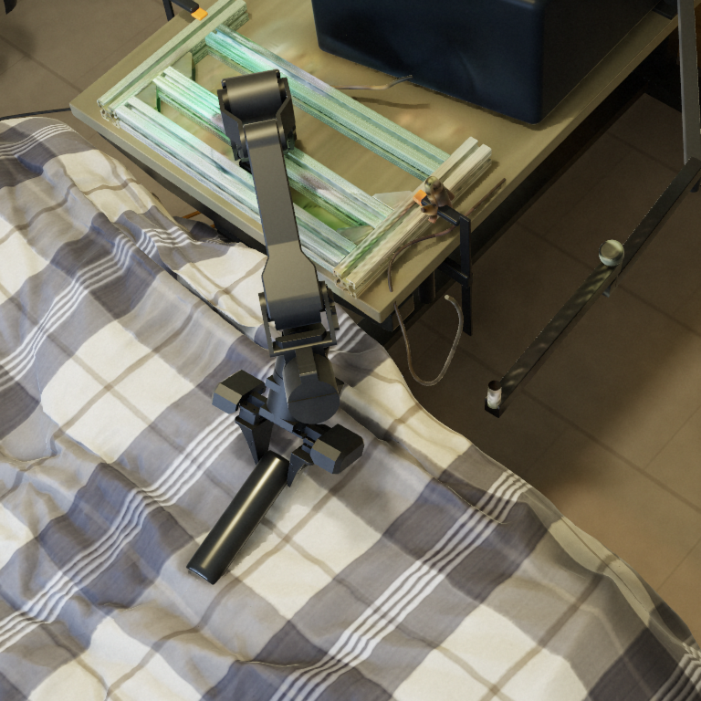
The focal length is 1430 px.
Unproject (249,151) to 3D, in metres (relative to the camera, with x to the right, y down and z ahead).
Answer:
(-0.112, -0.221, 1.586)

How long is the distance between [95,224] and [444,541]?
69.3 centimetres

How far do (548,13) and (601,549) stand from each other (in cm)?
69.5

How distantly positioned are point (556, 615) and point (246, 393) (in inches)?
17.41

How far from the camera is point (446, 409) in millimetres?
2623

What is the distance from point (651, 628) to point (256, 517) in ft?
1.60

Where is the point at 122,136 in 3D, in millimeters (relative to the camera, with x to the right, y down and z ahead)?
(-329, -309, 2068)

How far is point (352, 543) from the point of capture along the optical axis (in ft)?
5.62

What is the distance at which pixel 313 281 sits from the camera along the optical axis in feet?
5.17

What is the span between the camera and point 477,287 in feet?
9.11

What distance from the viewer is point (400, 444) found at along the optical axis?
1.77m

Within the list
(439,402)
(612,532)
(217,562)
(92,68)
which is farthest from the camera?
(92,68)

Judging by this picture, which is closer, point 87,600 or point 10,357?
point 87,600

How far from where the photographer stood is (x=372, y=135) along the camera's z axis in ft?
6.50

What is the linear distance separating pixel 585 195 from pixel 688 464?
0.64 metres

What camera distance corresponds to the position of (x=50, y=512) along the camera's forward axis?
1.76 metres

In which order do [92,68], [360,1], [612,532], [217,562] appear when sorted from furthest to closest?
1. [92,68]
2. [612,532]
3. [360,1]
4. [217,562]

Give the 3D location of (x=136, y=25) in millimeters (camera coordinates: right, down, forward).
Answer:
(-490, -745, 3276)

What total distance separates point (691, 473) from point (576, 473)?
0.20 metres

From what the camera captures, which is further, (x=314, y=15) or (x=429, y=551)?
(x=314, y=15)

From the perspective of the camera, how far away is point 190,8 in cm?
212.6

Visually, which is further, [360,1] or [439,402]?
[439,402]

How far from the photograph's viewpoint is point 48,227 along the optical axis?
2029 mm
